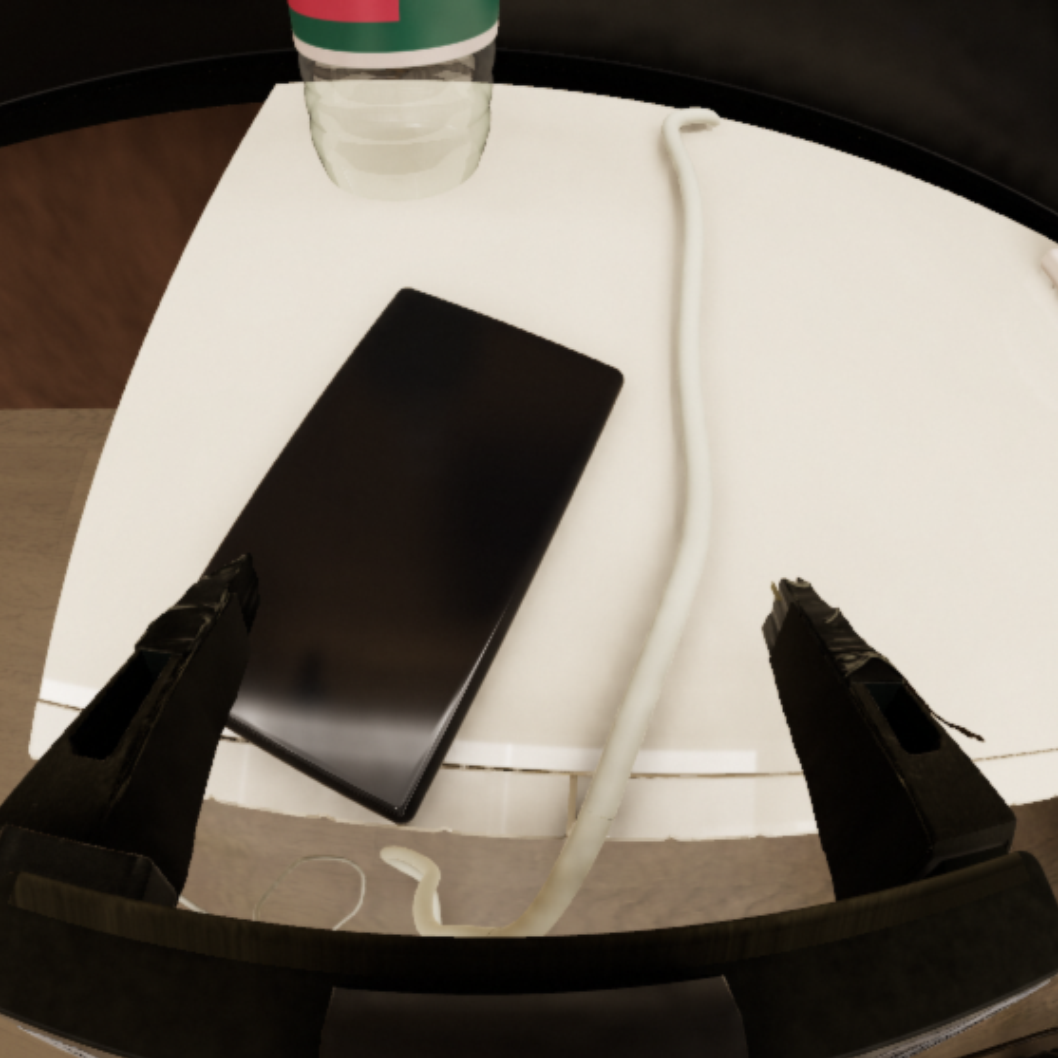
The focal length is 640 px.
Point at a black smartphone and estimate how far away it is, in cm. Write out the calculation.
Location: (405, 435)
Edges: (264, 475), (522, 603)
Apparent size = √((522 - 264)² + (603 - 475)²) = 288 px
True size ≈ 7.5 cm
Distance = focal length × true size / apparent size = 640 × 7.5 / 288 = 16.7 cm
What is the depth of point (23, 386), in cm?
63.6
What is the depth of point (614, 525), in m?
0.169
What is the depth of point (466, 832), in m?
0.140
